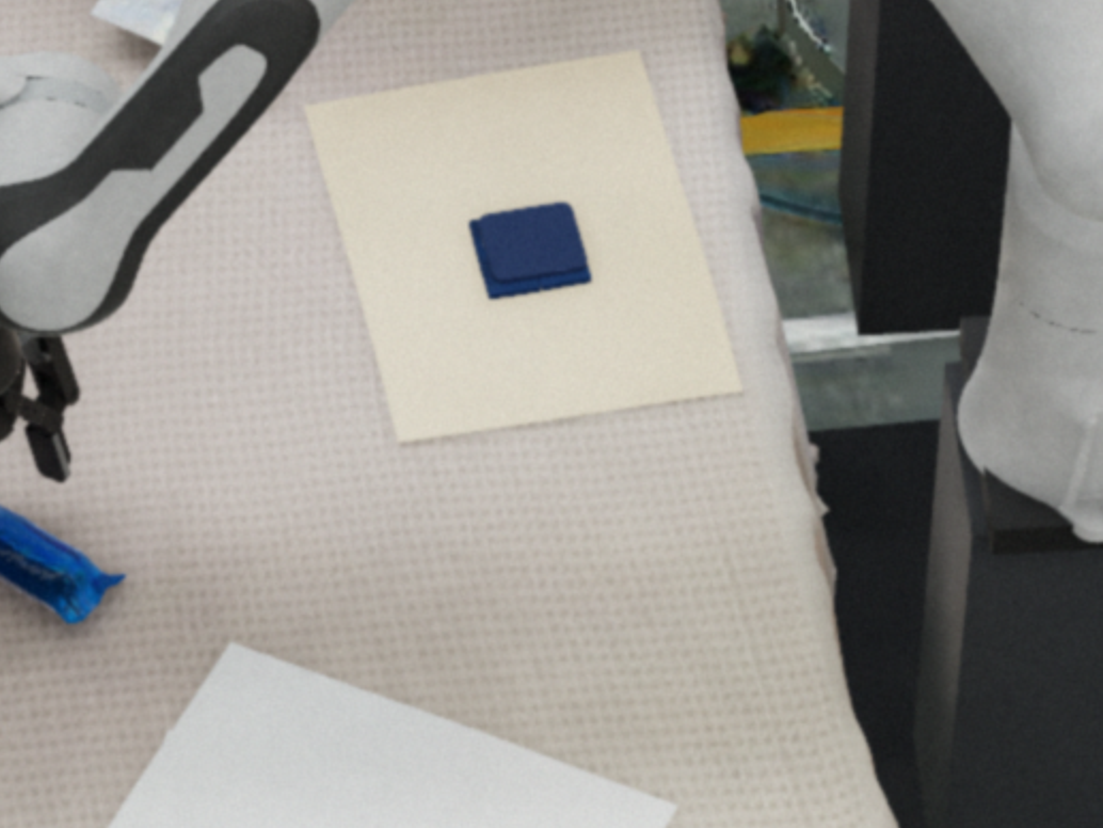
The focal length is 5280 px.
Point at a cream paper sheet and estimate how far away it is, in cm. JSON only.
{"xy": [613, 137], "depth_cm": 336.7}
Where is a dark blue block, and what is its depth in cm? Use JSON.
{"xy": [502, 237], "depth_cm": 331.0}
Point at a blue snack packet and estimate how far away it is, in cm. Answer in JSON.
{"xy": [60, 564], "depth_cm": 315.4}
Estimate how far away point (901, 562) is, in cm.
389.2
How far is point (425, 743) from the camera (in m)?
3.08
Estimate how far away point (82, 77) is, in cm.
294.7
